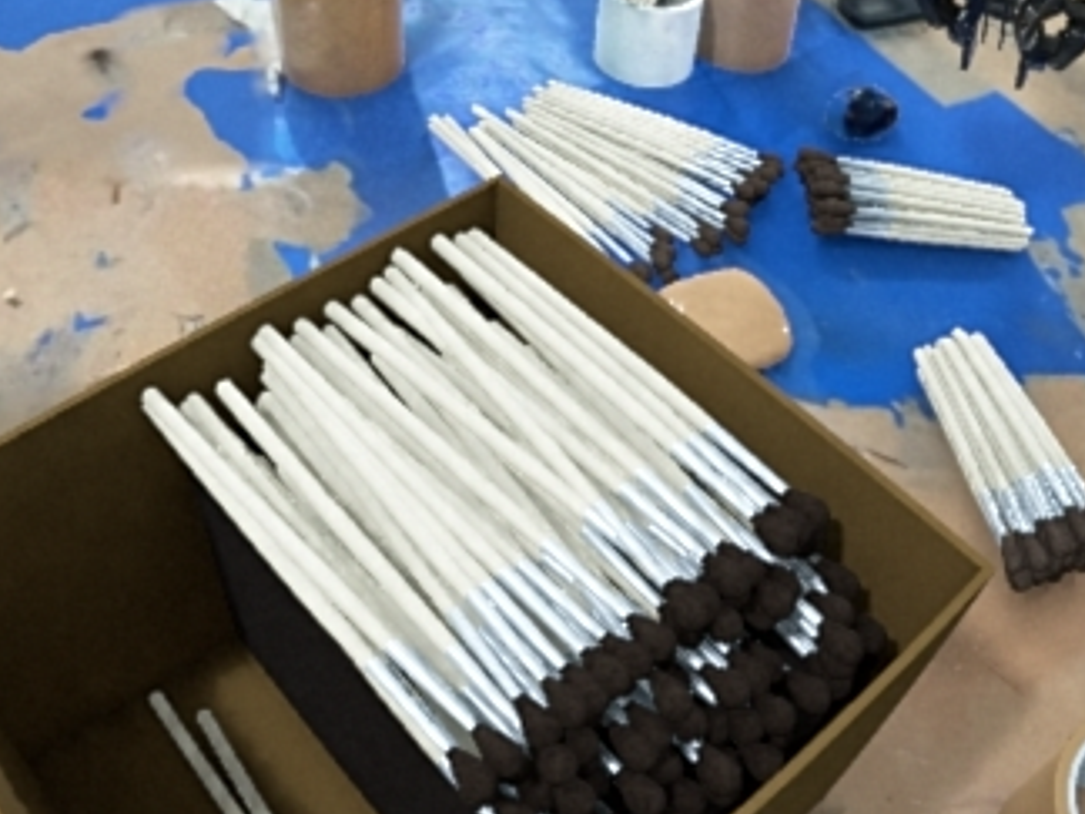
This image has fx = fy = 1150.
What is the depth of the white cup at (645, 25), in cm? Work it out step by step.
Real size ≈ 8.3 cm
Edge pixels: (596, 25), (699, 25)
Size in the image = 699 − 596 = 103 px
Depth = focal length × real size ÷ size in the image = 1150 × 8.3 ÷ 103 = 92.7 cm
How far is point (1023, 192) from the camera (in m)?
0.809
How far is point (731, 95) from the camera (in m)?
0.890
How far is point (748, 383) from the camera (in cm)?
40.7
